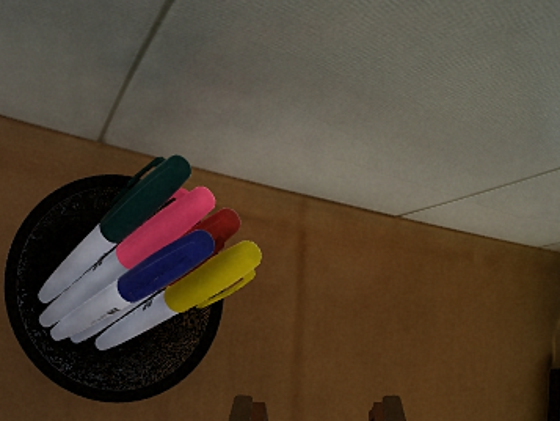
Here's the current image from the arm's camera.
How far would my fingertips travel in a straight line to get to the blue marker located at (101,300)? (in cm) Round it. 13 centimetres
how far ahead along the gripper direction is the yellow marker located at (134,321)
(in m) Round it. 0.08 metres
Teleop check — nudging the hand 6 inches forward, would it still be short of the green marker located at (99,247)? no
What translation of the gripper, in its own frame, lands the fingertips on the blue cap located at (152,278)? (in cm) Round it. left: 6 centimetres, then down: 1 centimetre, then forward: 7 centimetres
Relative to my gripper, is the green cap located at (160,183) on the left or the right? left
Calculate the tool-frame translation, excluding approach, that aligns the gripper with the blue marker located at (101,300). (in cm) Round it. left: 10 centimetres, then down: 3 centimetres
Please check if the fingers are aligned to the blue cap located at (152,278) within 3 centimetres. no
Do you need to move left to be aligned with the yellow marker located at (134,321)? yes
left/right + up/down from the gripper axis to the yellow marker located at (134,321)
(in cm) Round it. left: 9 centimetres, then down: 5 centimetres
